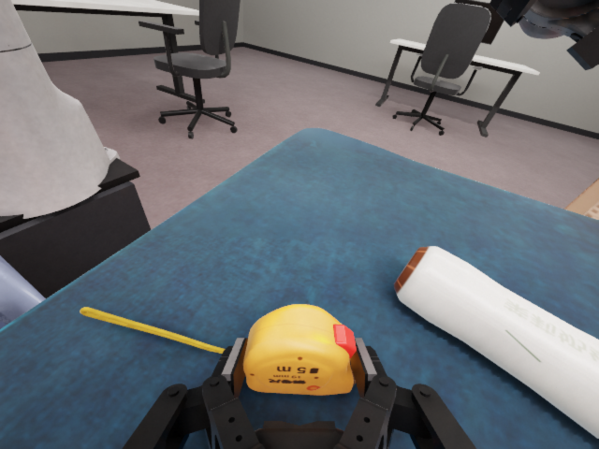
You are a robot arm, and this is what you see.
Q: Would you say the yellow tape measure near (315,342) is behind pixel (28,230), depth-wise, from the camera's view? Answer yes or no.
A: No.
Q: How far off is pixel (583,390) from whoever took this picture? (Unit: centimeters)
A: 16.2cm.
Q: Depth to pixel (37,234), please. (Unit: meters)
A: 0.259m.
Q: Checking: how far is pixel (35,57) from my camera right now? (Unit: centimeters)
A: 22.7cm.
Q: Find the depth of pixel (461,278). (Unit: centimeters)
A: 19.7cm.
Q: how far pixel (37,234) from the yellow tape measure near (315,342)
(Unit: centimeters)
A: 31.7cm.
